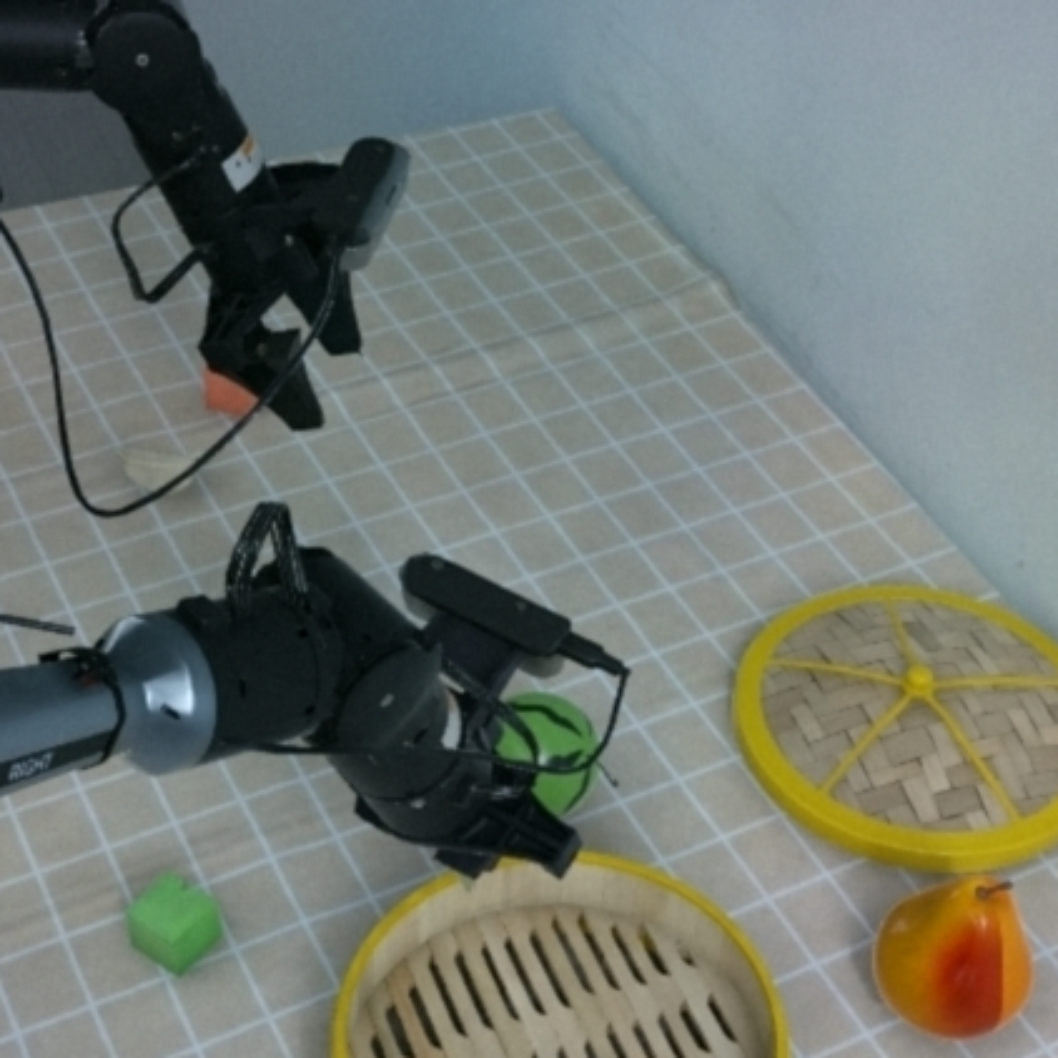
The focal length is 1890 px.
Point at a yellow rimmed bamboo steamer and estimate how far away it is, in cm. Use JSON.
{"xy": [698, 971], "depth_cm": 96.8}
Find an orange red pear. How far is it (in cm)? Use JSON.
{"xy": [951, 986], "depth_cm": 93.2}
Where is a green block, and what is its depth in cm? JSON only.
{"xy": [189, 923], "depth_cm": 97.5}
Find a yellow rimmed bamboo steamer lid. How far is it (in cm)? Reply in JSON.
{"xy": [961, 760], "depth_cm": 107.6}
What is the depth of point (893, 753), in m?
1.079
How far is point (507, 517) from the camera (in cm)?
125.7
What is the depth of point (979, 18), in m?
1.078
